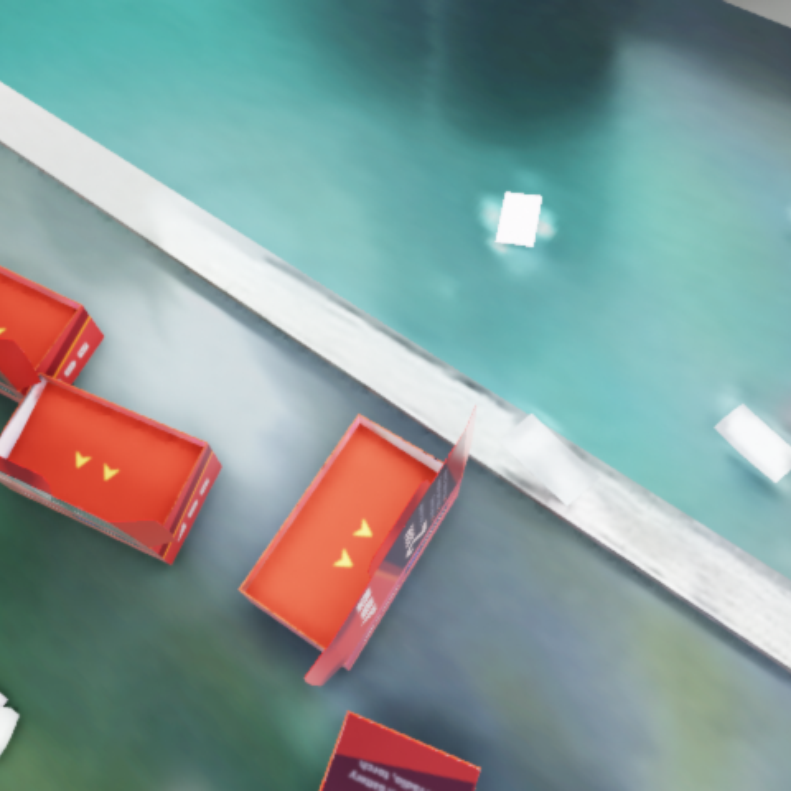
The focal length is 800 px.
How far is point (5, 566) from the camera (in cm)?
58.1
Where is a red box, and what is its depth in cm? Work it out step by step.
Position in the image: (56, 424)
Opposite edges: (37, 500), (88, 392)
Size in pixels = sqrt((88 - 37)**2 + (500 - 392)**2) = 119 px
Real size ~ 8.5 cm
Distance = focal length * real size / size in pixels = 800 * 8.5 / 119 = 57.1 cm
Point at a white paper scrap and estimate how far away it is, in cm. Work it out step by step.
Position in the image: (547, 457)
Opposite edges: (514, 427), (583, 491)
Size in pixels = sqrt((583 - 514)**2 + (491 - 427)**2) = 94 px
Real size ~ 6.3 cm
Distance = focal length * real size / size in pixels = 800 * 6.3 / 94 = 53.6 cm
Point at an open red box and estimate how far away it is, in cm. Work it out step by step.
Position in the image: (374, 488)
Opposite edges: (308, 488), (416, 561)
Size in pixels = sqrt((416 - 308)**2 + (561 - 488)**2) = 130 px
Real size ~ 8.5 cm
Distance = focal length * real size / size in pixels = 800 * 8.5 / 130 = 52.3 cm
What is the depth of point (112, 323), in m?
0.653
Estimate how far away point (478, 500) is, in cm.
56.2
